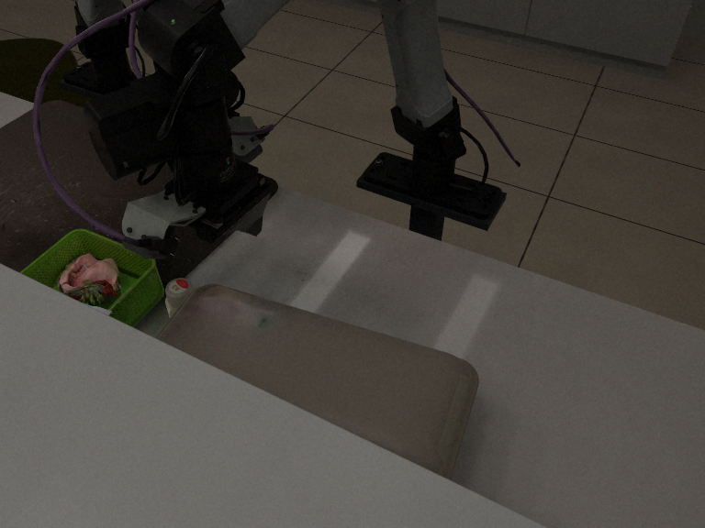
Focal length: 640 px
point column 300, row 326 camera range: 63.5 centimetres.
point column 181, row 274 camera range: 82.2 centimetres.
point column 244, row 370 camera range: 59.7 centimetres.
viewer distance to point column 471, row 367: 63.4 centimetres.
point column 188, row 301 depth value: 67.0 centimetres.
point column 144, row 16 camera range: 56.5 centimetres.
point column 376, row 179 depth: 95.0 centimetres.
